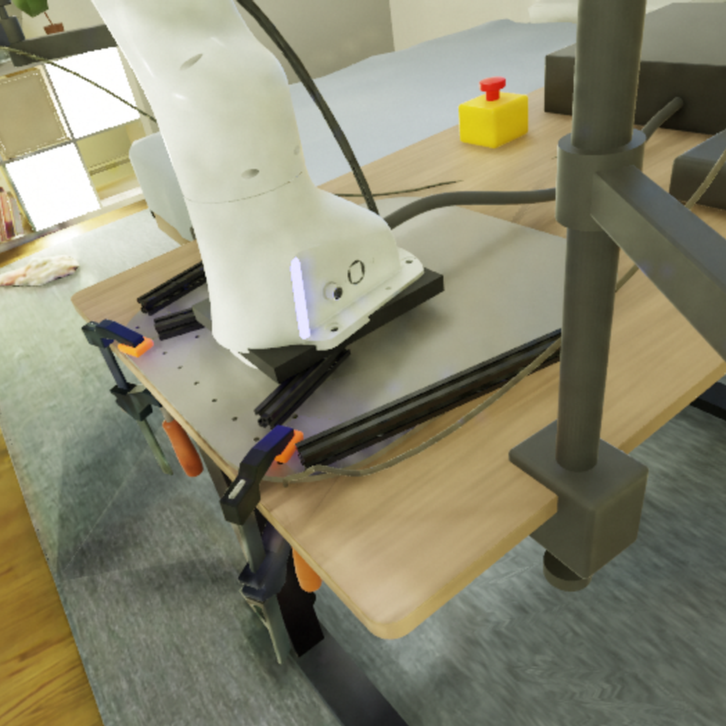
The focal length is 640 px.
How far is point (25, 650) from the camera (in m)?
1.34
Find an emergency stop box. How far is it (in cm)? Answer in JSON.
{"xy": [482, 112], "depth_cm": 99.0}
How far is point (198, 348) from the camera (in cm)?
68.8
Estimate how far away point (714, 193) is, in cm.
72.5
